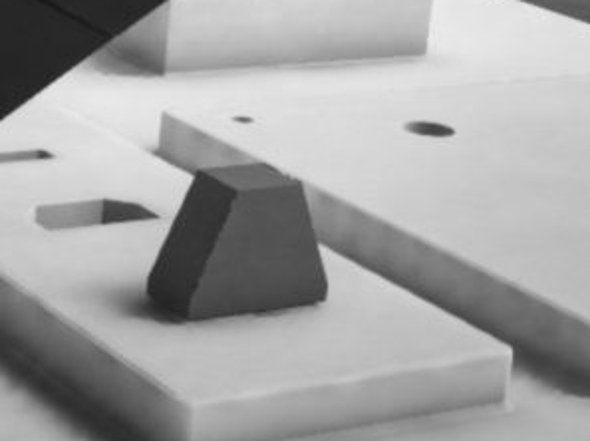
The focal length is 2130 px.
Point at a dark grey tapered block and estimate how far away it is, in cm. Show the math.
Position in the image: (225, 247)
Edge pixels: (159, 250), (313, 229)
Size in pixels = sqrt((313 - 159)^2 + (250 - 229)^2) = 155 px
Real size ≈ 2.0 cm
Distance from the camera = focal length * real size / size in pixels = 2130 * 2.0 / 155 = 27.5 cm
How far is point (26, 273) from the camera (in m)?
0.277
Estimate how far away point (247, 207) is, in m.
0.263
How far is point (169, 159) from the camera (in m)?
0.358
